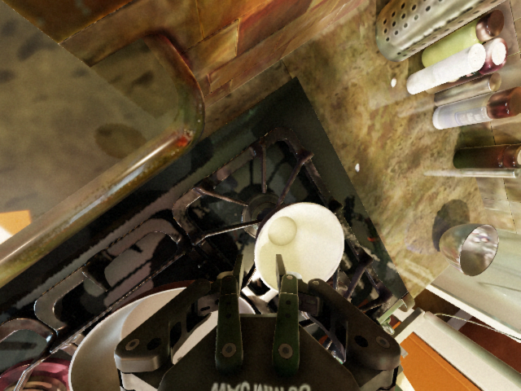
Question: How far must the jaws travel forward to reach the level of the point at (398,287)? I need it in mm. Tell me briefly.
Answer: 217 millimetres ahead.

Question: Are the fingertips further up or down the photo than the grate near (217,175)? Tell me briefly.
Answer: In the photo, the fingertips appear further down.

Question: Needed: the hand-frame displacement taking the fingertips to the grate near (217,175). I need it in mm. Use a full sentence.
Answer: It's 62 millimetres to the left, 85 millimetres up and 91 millimetres forward.

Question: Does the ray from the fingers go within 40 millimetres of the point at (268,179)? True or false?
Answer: False

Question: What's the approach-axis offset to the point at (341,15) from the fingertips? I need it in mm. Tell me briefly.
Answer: About 159 millimetres along the axis.

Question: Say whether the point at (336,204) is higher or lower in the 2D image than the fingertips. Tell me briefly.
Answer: In the 2D image, the point at (336,204) appears higher than the fingertips.

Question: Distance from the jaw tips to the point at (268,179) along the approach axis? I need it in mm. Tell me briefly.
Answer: It's 139 millimetres.

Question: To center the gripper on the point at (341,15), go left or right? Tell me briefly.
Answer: Right for the point at (341,15).

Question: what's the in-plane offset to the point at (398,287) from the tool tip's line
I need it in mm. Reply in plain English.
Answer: 339 millimetres to the right and 195 millimetres down in the gripper's own frame.

